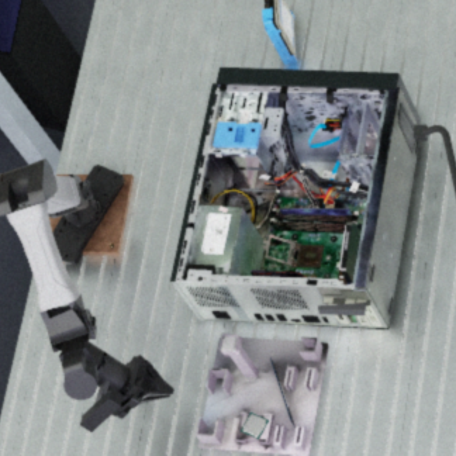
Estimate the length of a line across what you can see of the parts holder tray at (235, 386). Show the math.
Actual size ≈ 21.1 cm
Edges: (251, 451), (271, 339)
Size in the image = √((271 - 251)² + (451 - 339)²) = 114 px
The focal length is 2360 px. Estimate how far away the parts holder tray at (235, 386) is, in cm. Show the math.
Distance from the camera = focal length × actual size / size in the image = 2360 × 21.1 / 114 = 436.8 cm
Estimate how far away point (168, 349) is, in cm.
430.8
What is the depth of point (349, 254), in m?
4.22
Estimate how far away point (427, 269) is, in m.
4.24
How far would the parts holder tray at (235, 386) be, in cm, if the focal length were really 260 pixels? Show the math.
Distance from the camera = focal length × actual size / size in the image = 260 × 21.1 / 114 = 48.1 cm
